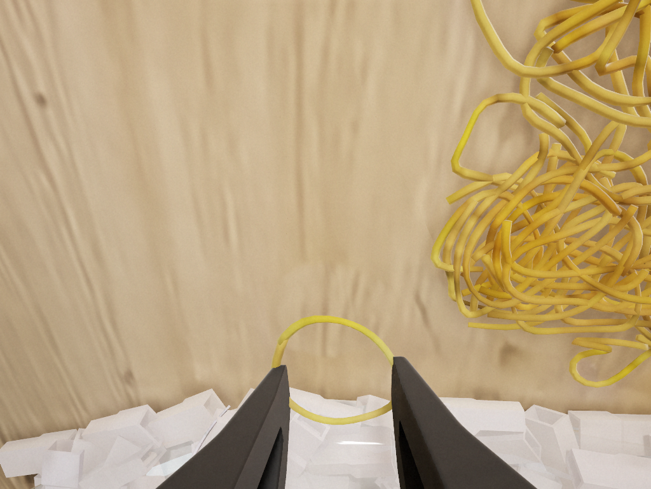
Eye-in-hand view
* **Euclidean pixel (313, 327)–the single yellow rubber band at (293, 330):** 3.9 centimeters
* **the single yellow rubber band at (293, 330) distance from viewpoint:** 10.3 centimeters
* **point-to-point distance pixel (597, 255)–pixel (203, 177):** 11.1 centimeters
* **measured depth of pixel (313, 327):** 14.1 centimeters
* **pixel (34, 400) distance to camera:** 16.3 centimeters
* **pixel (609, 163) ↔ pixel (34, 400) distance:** 20.1 centimeters
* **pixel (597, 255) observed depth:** 12.4 centimeters
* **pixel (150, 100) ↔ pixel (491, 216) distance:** 9.1 centimeters
